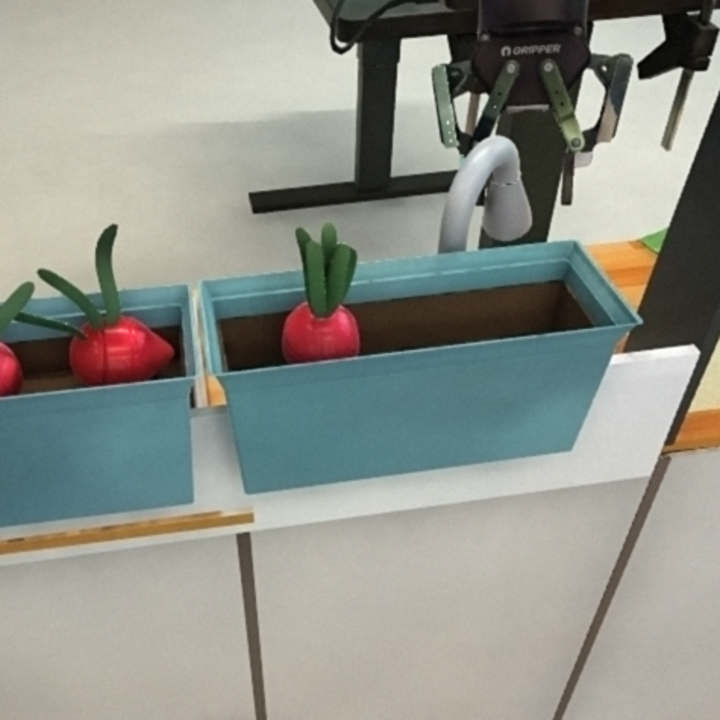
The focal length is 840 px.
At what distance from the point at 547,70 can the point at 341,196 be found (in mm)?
1458

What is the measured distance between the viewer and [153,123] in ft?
7.909

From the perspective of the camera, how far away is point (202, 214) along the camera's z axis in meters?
2.033

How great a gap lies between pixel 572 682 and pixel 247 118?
1.937 m

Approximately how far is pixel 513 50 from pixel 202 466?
371 mm

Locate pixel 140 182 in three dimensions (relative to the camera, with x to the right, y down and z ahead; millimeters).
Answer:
(-568, -455, 2146)

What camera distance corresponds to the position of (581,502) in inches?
27.51

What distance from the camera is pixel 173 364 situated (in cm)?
55.4

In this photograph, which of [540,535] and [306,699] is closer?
[540,535]

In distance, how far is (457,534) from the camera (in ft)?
2.270

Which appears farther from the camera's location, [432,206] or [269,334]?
[432,206]

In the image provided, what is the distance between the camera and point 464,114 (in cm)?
248.9

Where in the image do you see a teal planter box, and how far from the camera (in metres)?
(500, 344), 0.506 metres

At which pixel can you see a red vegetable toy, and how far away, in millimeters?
(303,338), 511 millimeters

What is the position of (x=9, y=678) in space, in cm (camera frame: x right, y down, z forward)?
(-30.5, 27.8, 69.4)

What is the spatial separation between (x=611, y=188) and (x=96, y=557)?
1851mm

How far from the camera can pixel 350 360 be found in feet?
1.598

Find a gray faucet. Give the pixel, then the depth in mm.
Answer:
(461,203), 576 mm

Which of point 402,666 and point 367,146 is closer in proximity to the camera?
point 402,666

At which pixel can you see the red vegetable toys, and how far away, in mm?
[137,360], 504 mm

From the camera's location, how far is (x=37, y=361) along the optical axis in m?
0.539
